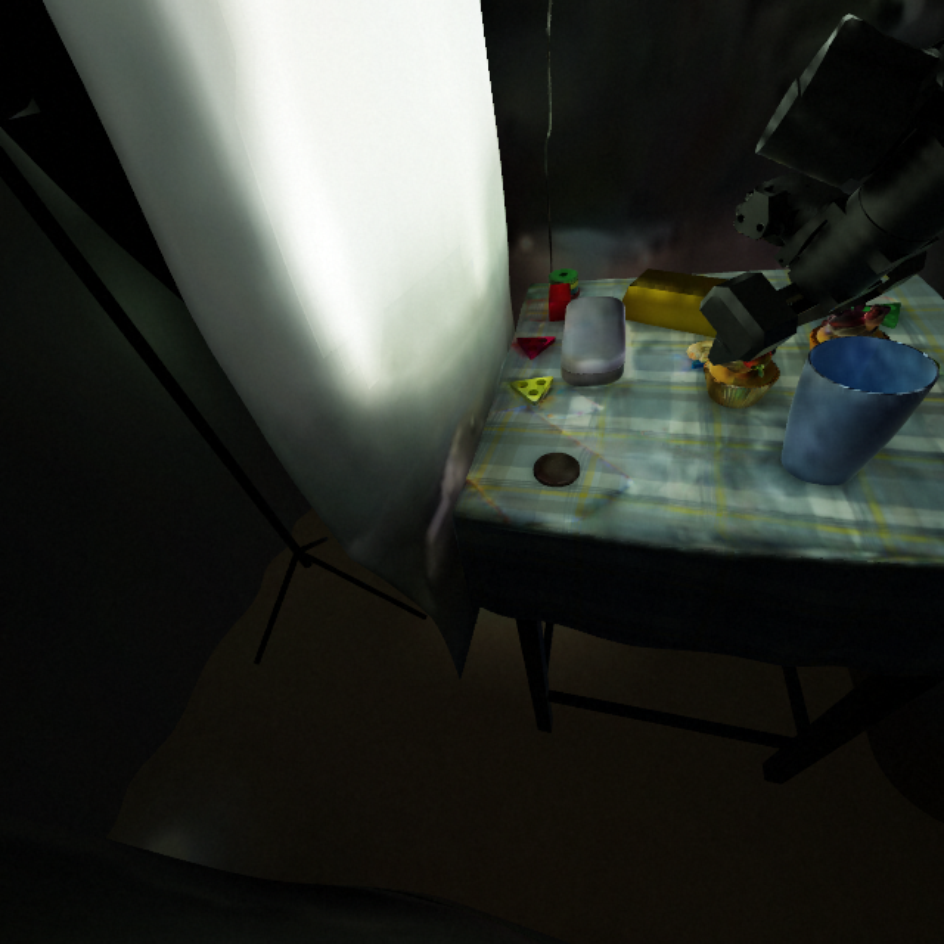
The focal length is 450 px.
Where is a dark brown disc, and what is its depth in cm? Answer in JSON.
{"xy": [547, 471], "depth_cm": 44.6}
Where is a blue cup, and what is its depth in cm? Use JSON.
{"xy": [870, 390], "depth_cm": 37.0}
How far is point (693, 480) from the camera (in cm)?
41.4
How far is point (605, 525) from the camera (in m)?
0.40
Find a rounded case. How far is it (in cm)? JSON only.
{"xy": [586, 325], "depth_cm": 56.3}
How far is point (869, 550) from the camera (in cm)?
34.1
